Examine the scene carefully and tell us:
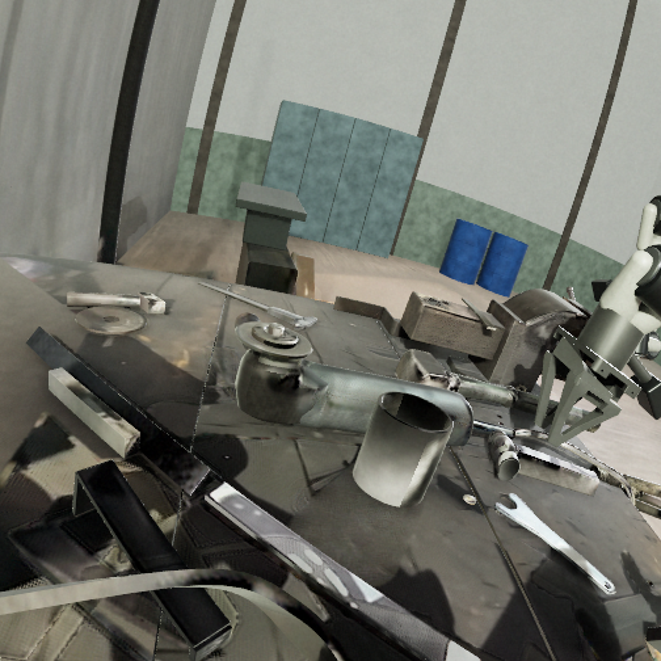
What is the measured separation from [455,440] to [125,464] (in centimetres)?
32.4

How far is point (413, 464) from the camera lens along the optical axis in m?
0.372

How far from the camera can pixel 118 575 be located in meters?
0.249

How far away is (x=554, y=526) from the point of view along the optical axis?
42.1 cm

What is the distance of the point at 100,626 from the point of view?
21.2cm

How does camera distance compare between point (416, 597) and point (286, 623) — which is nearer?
point (286, 623)

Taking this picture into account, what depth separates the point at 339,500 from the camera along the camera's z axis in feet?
1.238

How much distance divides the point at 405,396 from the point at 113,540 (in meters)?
0.258

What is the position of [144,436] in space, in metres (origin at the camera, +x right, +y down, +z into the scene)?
(-0.147, 0.080, 0.369)

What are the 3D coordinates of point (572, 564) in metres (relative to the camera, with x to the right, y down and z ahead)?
(0.220, 0.195, 0.371)

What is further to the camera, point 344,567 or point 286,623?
point 344,567

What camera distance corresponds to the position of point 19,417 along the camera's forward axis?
36.2 cm

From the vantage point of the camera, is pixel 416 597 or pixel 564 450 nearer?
pixel 416 597

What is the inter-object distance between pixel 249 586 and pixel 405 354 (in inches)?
19.60

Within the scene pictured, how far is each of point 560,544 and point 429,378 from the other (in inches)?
9.81

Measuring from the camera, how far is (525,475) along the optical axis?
0.493 m

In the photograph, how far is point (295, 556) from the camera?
0.300 metres
